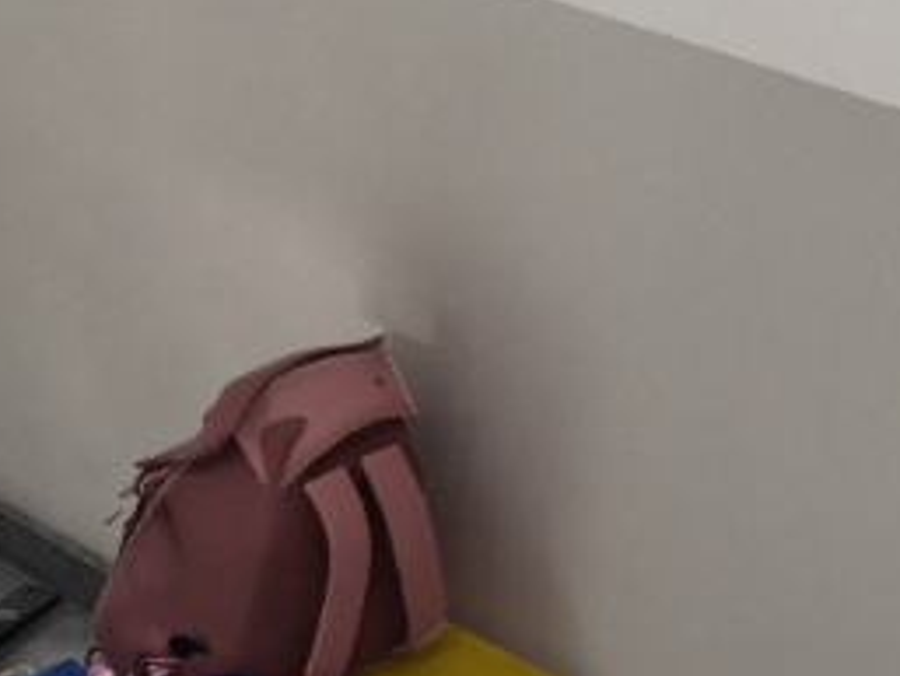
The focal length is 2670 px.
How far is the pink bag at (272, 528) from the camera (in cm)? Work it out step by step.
Physical size: about 29.5 cm
Opposite edges: (119, 550), (426, 506)
Apparent size = sqrt((426 - 119)^2 + (550 - 506)^2) = 310 px
Depth = focal length * physical size / apparent size = 2670 * 29.5 / 310 = 254.1 cm
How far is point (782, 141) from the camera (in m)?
2.156
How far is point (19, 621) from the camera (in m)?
3.085
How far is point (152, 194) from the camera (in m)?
2.809
